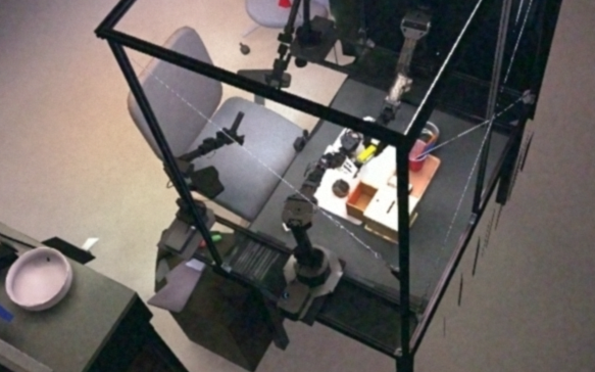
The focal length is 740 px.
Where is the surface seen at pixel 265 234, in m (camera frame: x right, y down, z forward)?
(-0.121, 0.185, 2.806)

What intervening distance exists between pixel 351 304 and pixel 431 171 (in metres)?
0.62

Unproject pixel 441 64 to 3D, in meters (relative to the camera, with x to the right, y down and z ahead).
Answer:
(0.598, -0.503, 3.067)

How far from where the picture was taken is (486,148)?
2.33 meters

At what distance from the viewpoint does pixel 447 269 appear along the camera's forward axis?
8.615ft

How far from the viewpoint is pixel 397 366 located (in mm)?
2664

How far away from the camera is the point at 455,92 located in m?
3.04

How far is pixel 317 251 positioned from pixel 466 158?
762mm

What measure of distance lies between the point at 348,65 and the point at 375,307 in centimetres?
111.3

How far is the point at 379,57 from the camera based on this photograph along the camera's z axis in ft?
10.48

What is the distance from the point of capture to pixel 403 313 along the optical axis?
214.8cm

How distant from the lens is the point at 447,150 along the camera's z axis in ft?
9.52

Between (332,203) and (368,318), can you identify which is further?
(332,203)

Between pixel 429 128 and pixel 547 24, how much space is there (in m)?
0.60

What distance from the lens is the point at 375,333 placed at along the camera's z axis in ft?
8.37

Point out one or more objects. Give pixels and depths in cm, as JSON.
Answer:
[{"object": "pale pink bowl", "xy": [30, 271], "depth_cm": 260.0}, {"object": "mauve flat panel", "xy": [184, 277], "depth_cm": 294.5}]

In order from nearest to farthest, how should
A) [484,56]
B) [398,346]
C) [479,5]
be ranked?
[479,5], [398,346], [484,56]

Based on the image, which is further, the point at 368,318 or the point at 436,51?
the point at 436,51
